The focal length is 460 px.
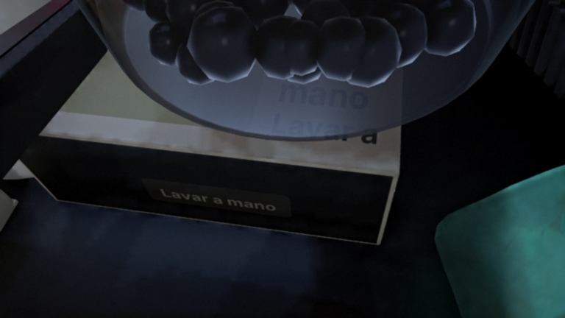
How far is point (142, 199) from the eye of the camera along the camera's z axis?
15.2cm

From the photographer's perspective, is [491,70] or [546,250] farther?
[491,70]

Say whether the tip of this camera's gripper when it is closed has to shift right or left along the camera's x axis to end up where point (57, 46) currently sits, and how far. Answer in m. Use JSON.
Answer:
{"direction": "left", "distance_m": 0.042}

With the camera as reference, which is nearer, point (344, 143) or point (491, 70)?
point (344, 143)

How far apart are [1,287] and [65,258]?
2.1cm

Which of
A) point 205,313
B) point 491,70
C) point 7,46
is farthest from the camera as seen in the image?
point 491,70

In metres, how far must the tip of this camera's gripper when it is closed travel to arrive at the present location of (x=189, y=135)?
0.05

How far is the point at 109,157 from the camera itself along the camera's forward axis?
5.20 inches

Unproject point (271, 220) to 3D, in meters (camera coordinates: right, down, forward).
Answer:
(-0.004, 0.020, 0.149)

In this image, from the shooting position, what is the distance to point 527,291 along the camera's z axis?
0.333 ft

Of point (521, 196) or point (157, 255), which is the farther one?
point (157, 255)

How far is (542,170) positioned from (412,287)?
0.220 ft

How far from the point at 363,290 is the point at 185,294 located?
5.6cm

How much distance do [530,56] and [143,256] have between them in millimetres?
125

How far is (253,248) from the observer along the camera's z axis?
152 mm

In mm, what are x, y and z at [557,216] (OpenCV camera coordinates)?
(66, 14, 110)

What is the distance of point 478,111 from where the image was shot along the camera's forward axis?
18.0 cm

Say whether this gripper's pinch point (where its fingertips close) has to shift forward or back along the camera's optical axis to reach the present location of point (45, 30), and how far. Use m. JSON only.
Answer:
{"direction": "back", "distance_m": 0.017}

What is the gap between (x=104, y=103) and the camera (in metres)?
0.13

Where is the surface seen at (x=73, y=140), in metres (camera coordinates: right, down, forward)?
(-0.058, -0.005, 0.127)

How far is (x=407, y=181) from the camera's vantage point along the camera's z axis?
164 mm

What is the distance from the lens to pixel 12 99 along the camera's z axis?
2.56 inches

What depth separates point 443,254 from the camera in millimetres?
125

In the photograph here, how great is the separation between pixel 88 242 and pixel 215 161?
0.06 m

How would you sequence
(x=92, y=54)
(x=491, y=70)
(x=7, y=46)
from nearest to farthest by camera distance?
1. (x=7, y=46)
2. (x=92, y=54)
3. (x=491, y=70)

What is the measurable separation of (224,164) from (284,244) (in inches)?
1.66

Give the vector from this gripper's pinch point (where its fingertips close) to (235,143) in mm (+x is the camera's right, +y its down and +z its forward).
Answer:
(-17, 24, 29)
